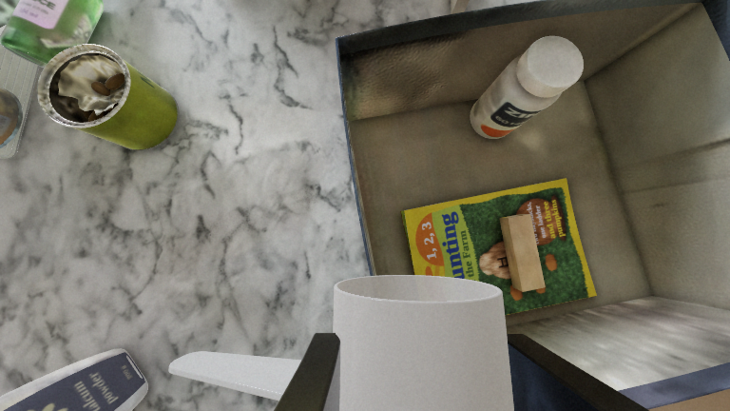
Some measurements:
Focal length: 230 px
> For the spot at column 407, row 65 and the spot at column 139, row 20, which is farther from the camera?
the spot at column 139, row 20
> How far is the wooden block at column 525, row 276 from me, looking through this camera?
0.232 m
> What's the depth of the white jar at column 489, row 118 in this frame?
0.244 m
